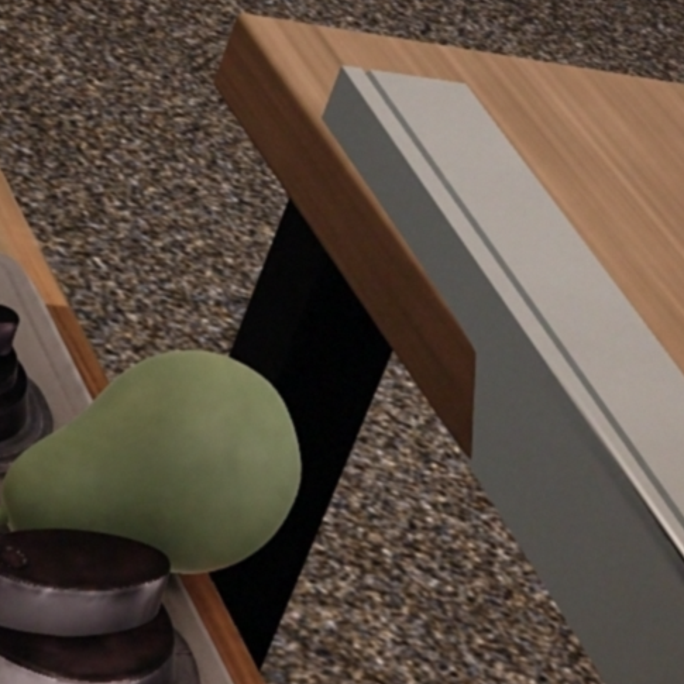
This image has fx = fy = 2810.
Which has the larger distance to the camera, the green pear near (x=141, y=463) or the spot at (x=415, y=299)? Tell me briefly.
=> the spot at (x=415, y=299)
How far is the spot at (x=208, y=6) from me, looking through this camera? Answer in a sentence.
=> I'd estimate 2.26 meters.
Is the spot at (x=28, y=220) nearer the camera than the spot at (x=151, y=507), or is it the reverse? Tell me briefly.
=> The spot at (x=151, y=507), by the look of it.
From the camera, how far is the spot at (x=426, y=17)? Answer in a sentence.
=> It's roughly 2.40 meters from the lens.
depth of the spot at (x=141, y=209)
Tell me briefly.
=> Approximately 1.91 meters.
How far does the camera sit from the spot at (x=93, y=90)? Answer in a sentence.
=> Its depth is about 2.04 meters.
